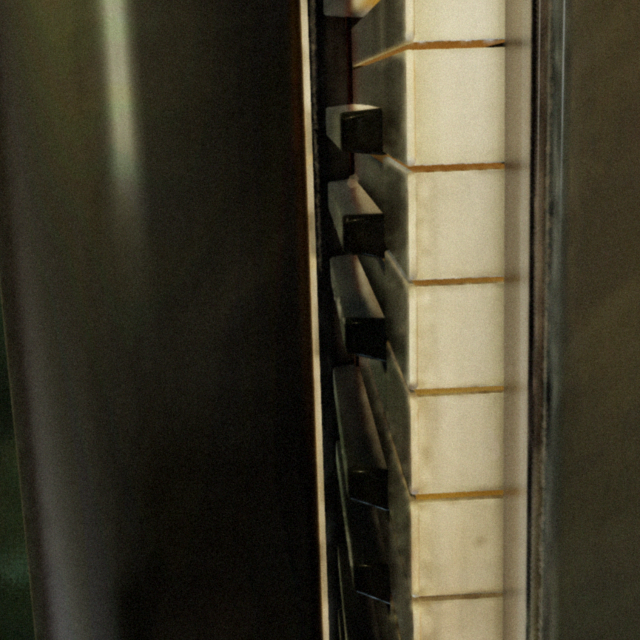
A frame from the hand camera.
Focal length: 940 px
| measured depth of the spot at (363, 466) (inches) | 10.1 |
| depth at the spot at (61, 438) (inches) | 6.5 |
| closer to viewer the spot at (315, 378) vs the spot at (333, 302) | spot at (315, 378) |
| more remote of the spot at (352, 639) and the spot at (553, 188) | spot at (352, 639) |
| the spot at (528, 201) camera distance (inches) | 6.7 |
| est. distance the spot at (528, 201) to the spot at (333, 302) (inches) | 7.0 |
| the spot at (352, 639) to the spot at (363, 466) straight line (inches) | 3.0 |
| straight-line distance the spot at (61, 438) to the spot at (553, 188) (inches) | 3.8 |
